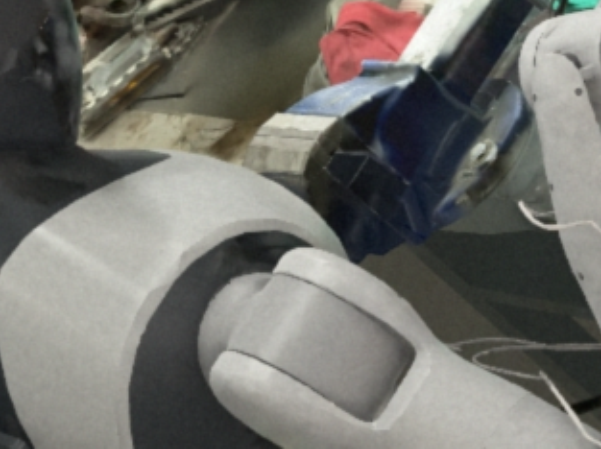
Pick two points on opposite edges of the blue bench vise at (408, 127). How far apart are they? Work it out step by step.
Actual span ≈ 15.3 cm
Edges: (346, 82), (495, 189)
Span in the image = √((495 − 346)² + (189 − 82)²) = 183 px
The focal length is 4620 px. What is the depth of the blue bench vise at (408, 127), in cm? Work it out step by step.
Depth = focal length × actual span / span in the image = 4620 × 15.3 / 183 = 386.3 cm
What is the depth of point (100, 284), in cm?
322.3
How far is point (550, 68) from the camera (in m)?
3.037
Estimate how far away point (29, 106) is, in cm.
324.4
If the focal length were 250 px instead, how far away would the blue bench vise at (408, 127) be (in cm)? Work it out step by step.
Depth = focal length × actual span / span in the image = 250 × 15.3 / 183 = 20.9 cm
